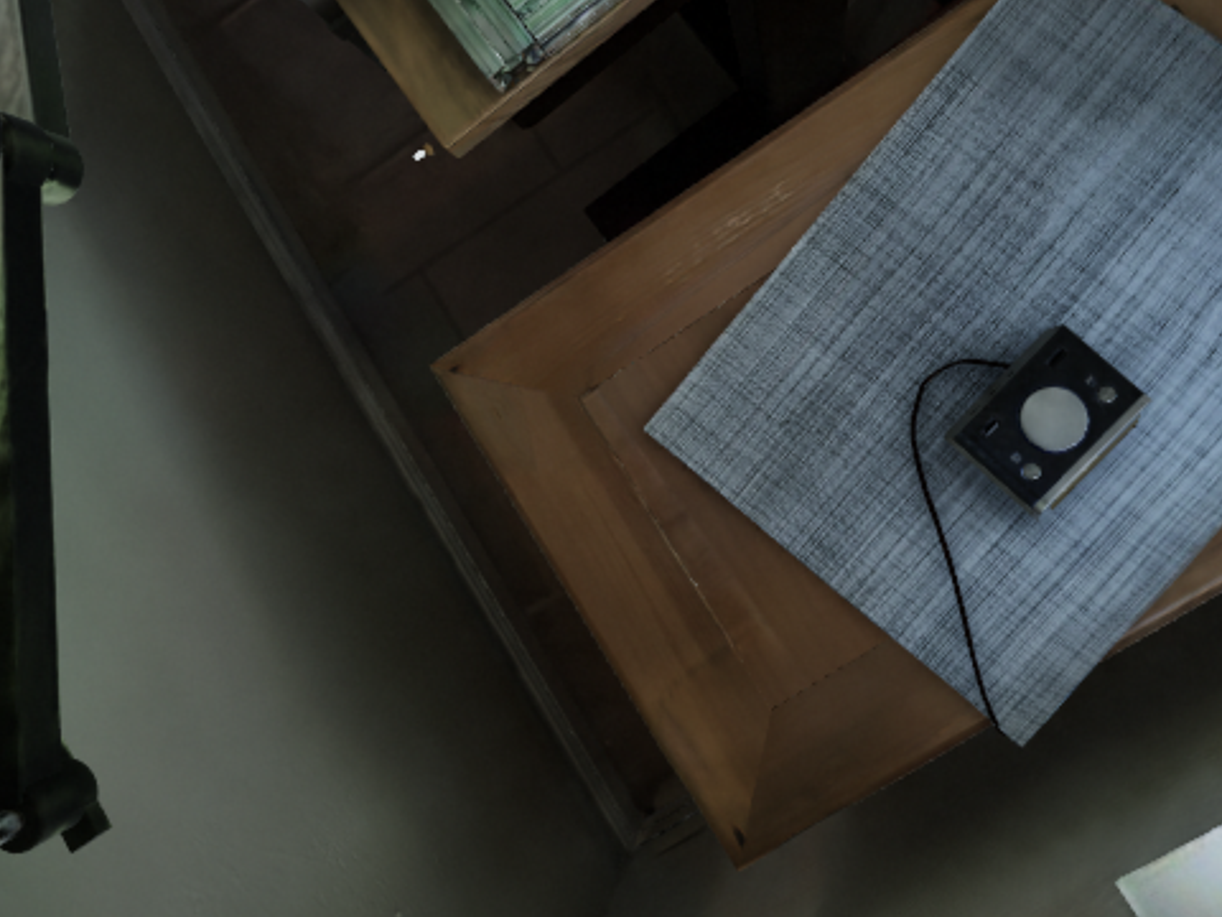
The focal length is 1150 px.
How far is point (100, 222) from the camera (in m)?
1.102
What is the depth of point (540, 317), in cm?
84.3
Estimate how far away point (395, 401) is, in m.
1.532
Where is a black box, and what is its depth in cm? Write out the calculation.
Position in the image: (1093, 406)
Endpoints: (990, 479), (1108, 361)
Size in the image = √((1108 − 990)² + (479 − 361)²) = 167 px
True size ≈ 10.1 cm
Distance = focal length × true size ÷ size in the image = 1150 × 10.1 ÷ 167 = 69.6 cm
